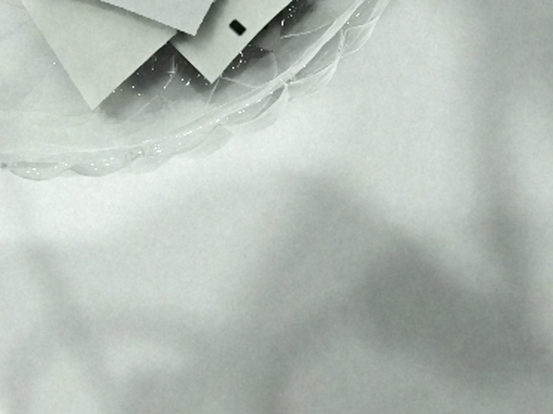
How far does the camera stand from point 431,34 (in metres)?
0.133

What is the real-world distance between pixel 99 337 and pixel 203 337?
0.030 meters

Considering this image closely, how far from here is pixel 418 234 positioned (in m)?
0.134

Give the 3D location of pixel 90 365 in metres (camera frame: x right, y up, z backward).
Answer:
(-0.052, -0.043, -0.141)

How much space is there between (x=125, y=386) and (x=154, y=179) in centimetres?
5.7

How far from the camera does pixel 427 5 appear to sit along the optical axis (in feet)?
0.438

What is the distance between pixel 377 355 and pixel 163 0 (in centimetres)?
10.0

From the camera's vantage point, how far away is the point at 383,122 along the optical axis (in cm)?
13.5

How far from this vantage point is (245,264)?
0.452 feet

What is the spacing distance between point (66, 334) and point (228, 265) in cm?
5.1

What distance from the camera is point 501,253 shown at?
5.21 inches

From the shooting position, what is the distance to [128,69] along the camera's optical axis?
11.9cm

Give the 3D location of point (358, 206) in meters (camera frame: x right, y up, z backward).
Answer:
(0.020, 0.000, -0.135)

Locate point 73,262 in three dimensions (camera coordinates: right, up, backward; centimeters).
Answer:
(-5.5, -1.4, -14.1)

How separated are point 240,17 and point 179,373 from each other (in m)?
0.090

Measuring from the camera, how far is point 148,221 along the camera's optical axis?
14.0 cm

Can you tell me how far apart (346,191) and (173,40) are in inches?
2.18

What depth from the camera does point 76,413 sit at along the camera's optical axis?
142mm
